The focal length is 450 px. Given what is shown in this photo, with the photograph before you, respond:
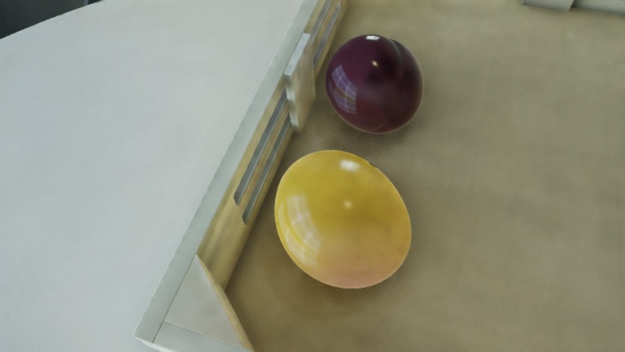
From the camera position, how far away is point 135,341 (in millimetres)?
214

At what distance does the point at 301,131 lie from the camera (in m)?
0.267

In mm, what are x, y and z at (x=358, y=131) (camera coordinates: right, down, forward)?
(27, -26, 265)

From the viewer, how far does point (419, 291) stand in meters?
0.214

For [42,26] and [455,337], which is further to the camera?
[42,26]

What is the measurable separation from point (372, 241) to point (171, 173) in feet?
0.461

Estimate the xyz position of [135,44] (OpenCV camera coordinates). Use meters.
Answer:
(-0.127, -0.095, 0.323)

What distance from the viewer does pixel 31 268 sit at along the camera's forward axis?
237 mm

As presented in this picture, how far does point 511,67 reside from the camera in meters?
0.285

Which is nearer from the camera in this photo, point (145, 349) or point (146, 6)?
point (145, 349)

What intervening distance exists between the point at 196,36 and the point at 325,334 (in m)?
0.228

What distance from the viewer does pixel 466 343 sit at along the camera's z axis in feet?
0.658

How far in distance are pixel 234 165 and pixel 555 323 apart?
6.33 inches

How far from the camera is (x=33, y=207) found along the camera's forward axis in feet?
0.842

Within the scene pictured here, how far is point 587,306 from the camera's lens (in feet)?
0.676

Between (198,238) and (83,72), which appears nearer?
(198,238)

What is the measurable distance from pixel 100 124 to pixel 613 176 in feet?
0.989
